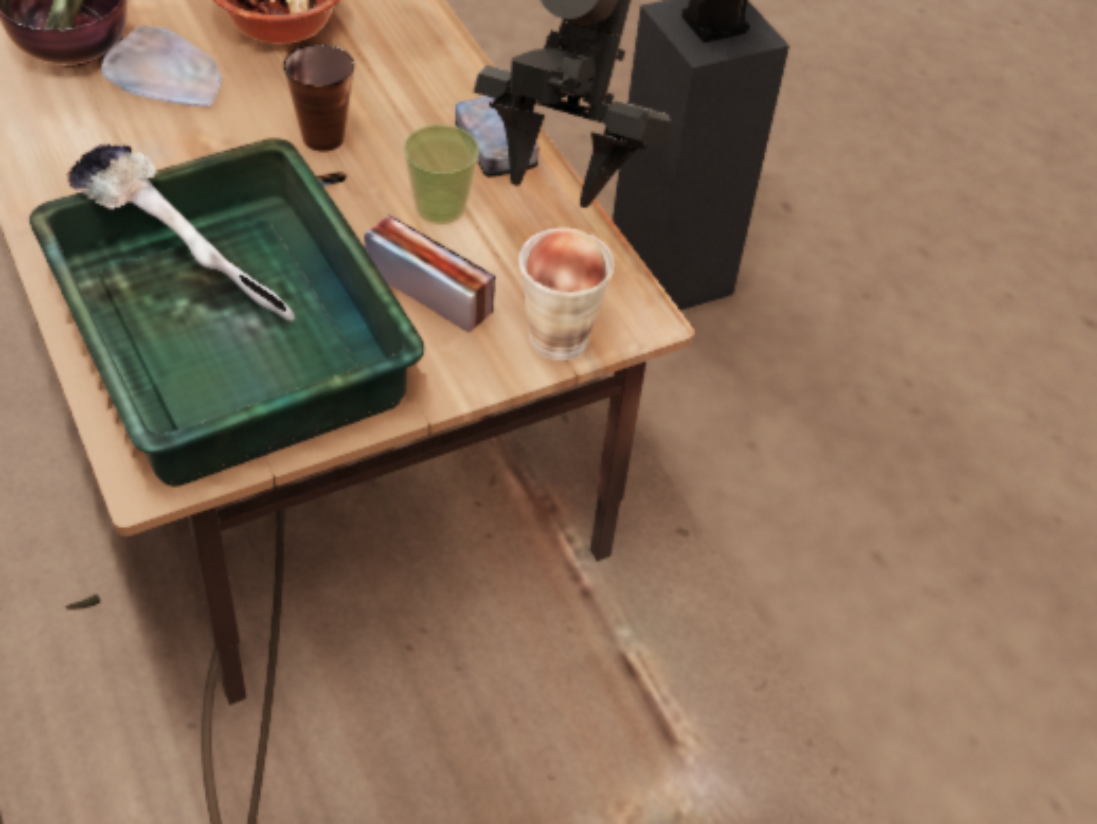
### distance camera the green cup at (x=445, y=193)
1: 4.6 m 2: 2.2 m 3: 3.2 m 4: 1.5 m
4

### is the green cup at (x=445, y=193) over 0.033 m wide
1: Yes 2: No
1

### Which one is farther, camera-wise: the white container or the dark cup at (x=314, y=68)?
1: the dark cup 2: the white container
1

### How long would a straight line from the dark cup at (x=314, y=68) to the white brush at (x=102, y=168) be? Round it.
0.3 m.

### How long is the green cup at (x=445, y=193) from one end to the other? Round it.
0.1 m.

